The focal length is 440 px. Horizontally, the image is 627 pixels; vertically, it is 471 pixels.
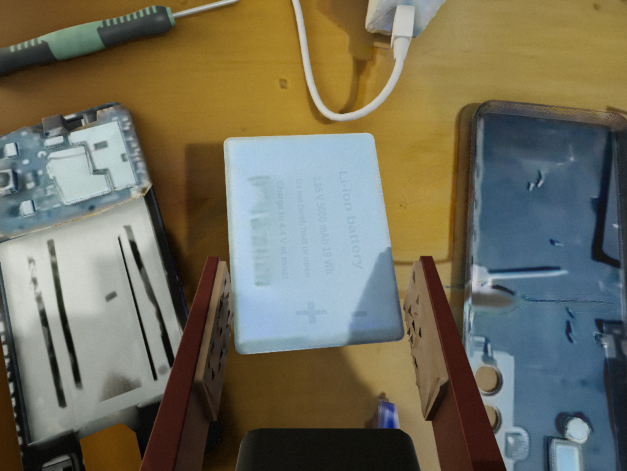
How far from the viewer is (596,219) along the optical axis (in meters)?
0.203

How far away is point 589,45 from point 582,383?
171 mm

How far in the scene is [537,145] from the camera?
0.213 meters

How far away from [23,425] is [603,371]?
23.5 cm

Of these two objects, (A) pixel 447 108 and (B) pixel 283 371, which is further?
(A) pixel 447 108

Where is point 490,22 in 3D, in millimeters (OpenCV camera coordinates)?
(94, -112, 235)

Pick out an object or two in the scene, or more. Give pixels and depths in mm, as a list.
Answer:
- phone main circuit board (103, 175): 197 mm
- white charging cord (307, 59): 223 mm
- green screwdriver (14, 55): 213 mm
- white usb plug (400, 38): 194 mm
- phone battery (340, 237): 148 mm

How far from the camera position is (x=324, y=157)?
0.511 feet

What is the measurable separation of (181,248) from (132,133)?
0.059 m

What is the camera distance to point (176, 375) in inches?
4.08

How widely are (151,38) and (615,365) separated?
0.872 feet

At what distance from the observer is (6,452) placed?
17.5 centimetres

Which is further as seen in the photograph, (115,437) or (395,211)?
(395,211)

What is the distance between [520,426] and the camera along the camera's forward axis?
178mm

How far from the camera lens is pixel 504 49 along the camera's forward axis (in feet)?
0.755

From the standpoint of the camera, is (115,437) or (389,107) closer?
(115,437)

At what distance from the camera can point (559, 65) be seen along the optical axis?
227 mm

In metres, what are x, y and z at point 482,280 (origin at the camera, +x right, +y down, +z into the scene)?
(0.074, 0.020, 0.194)
